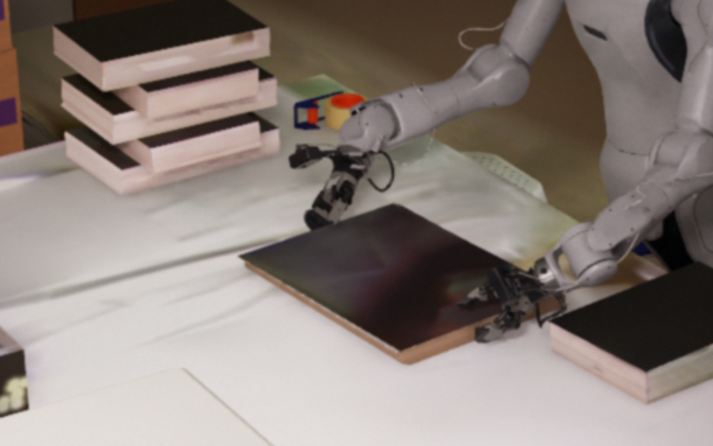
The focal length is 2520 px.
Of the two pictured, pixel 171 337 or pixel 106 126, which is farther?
pixel 106 126

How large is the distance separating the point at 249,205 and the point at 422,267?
51.5 centimetres

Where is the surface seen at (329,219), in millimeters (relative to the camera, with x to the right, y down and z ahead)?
(-54, -7, 4946)

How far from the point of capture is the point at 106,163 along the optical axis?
5.246m

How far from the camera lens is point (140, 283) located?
4.848 m

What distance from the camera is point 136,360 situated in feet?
14.975

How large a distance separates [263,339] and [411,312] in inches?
10.86

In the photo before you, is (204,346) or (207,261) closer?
(204,346)

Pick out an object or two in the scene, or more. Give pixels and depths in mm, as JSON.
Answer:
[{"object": "tape roll", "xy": [337, 103], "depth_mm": 5515}]

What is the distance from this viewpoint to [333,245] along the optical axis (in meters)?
4.896

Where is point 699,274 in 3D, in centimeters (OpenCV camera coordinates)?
(63.9, 9.5, 469.6)

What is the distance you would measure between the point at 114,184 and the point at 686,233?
1183 millimetres

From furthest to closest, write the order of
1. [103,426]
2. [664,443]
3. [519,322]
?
[519,322], [664,443], [103,426]

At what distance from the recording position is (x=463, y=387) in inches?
175.15

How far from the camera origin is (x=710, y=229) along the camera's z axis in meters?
5.096

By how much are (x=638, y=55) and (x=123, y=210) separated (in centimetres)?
110.1

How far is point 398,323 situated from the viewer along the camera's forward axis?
15.066 ft

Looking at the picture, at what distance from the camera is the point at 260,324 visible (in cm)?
468.3
